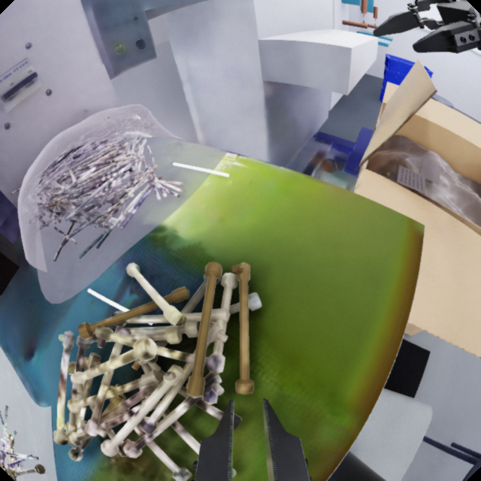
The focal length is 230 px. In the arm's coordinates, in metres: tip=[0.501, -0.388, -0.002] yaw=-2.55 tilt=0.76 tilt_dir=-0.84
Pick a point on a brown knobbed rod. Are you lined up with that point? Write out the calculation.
Brown knobbed rod: pixel (240, 271)
Spot straight below the gripper: (250, 397)
Offset right in the image ~ -0.002 m
Offset up in the image ~ 0.077 m
Image right, in the arm's axes = (cos(yaw), sin(yaw)) = (cos(-2.55), sin(-2.55)) = (-0.830, -0.558)
Image up, in the arm's axes = (-sin(yaw), cos(yaw)) = (0.558, -0.830)
Move = offset right * image right + offset up * image up = -0.002 * (-0.830, -0.558) + 0.077 * (0.558, -0.830) = (0.045, -0.063) m
New position = tip + move = (0.501, -0.388) + (0.045, -0.063) = (0.546, -0.451) m
Length of the move = sqrt(0.045**2 + (-0.063)**2) = 0.077 m
Lined up (within 0.02 m)? 0.077 >= 0.02, so no
